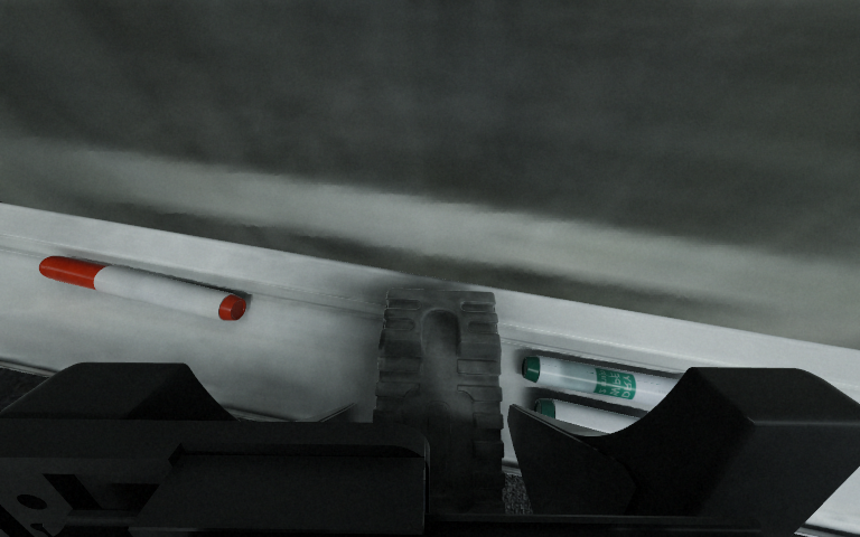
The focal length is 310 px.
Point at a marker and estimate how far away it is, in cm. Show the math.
Pixel: (199, 305)
Opposite edges: (95, 276), (245, 311)
Span in the image = √((245 - 95)² + (311 - 276)²) = 154 px
Physical span ≈ 9.6 cm
Depth = focal length × physical span / span in the image = 310 × 9.6 / 154 = 19.3 cm
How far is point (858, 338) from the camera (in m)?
0.684
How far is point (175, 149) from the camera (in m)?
0.555
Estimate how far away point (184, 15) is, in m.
0.358
